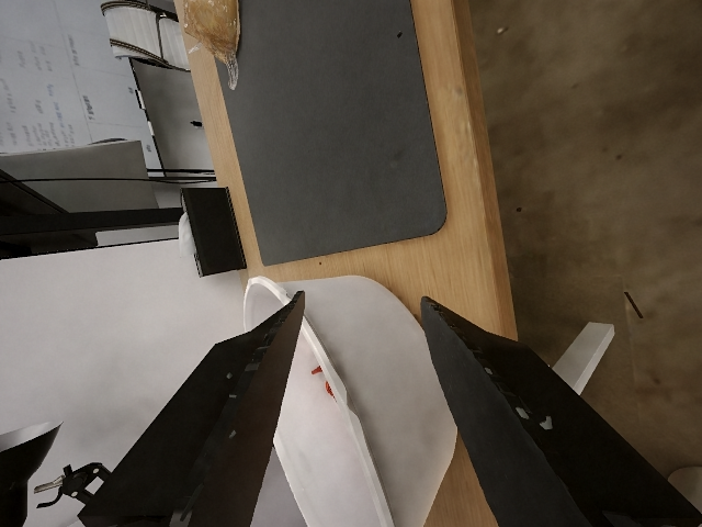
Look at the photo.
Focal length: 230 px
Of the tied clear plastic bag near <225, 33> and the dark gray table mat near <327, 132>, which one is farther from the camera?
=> Probably the tied clear plastic bag.
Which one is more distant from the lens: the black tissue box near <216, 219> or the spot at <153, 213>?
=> The spot at <153, 213>, I'd say.
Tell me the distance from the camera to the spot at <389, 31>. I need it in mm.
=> The camera is 148 mm from the spot at <389, 31>.
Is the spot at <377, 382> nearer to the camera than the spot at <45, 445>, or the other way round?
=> The spot at <377, 382> is closer.
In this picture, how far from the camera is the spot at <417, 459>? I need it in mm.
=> Estimated at 123 mm.
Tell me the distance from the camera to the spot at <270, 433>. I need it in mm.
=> It's roughly 43 mm from the lens.
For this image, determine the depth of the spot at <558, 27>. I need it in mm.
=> About 586 mm from the camera.
